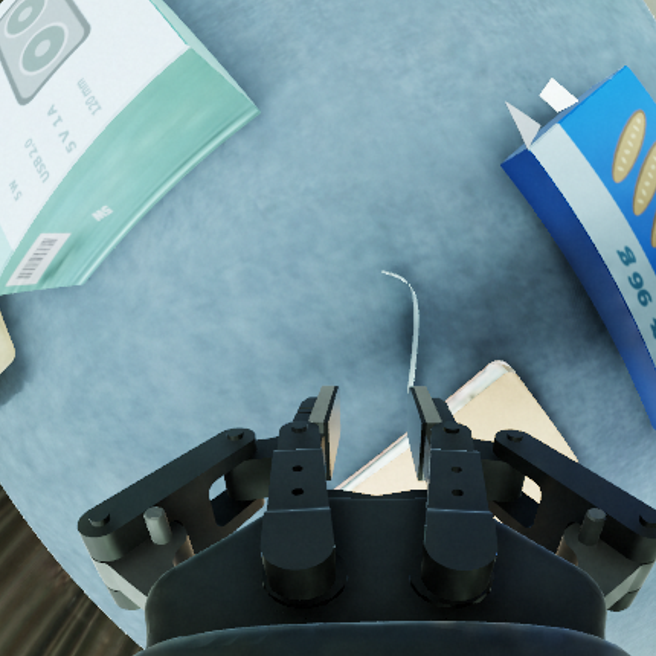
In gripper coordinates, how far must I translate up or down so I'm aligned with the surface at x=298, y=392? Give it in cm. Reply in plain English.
For the arm to point straight at the surface at x=298, y=392, its up/down shift in the gripper's frame is 1.9cm down.
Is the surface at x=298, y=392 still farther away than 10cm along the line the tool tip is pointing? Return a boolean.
false
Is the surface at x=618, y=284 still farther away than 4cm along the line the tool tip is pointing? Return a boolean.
false
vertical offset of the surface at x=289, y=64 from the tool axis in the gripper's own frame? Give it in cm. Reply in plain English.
The gripper's vertical error to the surface at x=289, y=64, expressed in its own frame, is 17.5cm up.
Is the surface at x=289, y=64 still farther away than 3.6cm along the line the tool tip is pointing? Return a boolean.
true
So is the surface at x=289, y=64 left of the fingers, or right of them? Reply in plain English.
The surface at x=289, y=64 is positioned to the gripper's left.
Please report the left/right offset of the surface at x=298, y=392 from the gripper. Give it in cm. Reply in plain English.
Compared with the fingertips, the surface at x=298, y=392 sits off to the side by 4.4cm to the left.
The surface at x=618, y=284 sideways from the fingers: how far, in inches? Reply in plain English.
The arm's lateral step to align the jaws with the surface at x=618, y=284 is 4.7in to the right.
